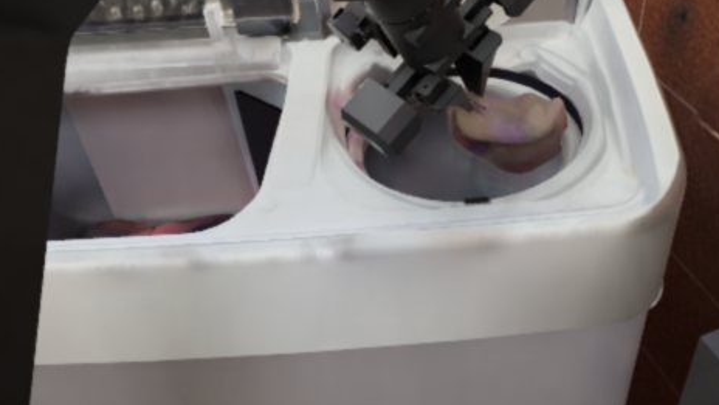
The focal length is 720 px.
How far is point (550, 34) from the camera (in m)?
0.709
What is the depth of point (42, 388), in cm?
62.4
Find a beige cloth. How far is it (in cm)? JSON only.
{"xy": [502, 137], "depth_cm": 64.8}
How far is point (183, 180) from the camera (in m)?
0.952
